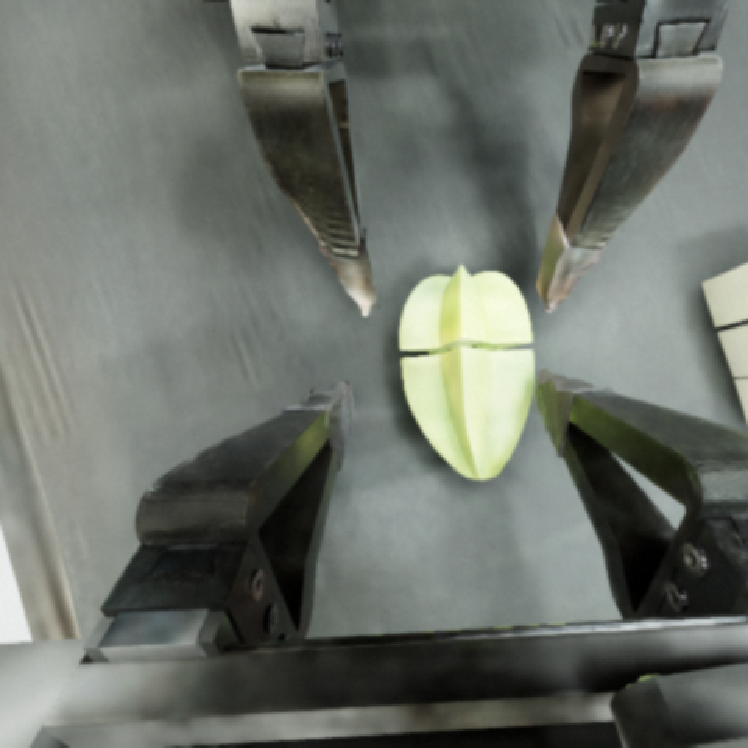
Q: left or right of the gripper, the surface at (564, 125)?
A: right
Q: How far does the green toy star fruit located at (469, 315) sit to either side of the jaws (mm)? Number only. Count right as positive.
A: 9
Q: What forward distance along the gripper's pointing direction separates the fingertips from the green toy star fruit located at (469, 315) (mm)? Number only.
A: 5
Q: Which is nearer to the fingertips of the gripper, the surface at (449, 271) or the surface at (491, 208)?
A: surface at (449, 271)
